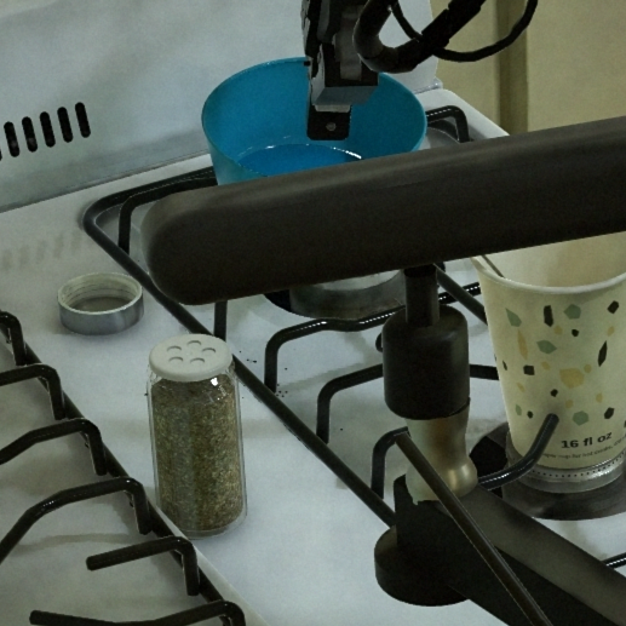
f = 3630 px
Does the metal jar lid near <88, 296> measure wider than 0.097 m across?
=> no
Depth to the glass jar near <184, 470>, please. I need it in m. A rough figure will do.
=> approximately 1.7 m
